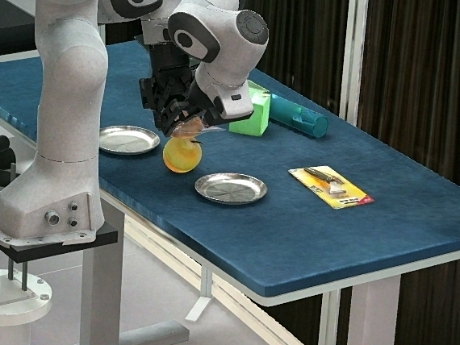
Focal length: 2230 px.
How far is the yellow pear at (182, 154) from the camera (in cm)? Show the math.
Real span ≈ 7.4 cm
Edge pixels: (163, 154), (201, 154)
Span in the image = 201 - 163 = 38 px
Depth = focal length × real span / span in the image = 2230 × 7.4 / 38 = 434.3 cm
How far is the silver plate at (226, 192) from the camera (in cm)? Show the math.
Real span ≈ 13.7 cm
Edge pixels: (195, 188), (267, 188)
Span in the image = 267 - 195 = 72 px
Depth = focal length × real span / span in the image = 2230 × 13.7 / 72 = 424.3 cm
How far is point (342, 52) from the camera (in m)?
4.741
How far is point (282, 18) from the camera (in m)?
4.916
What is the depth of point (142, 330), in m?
5.196
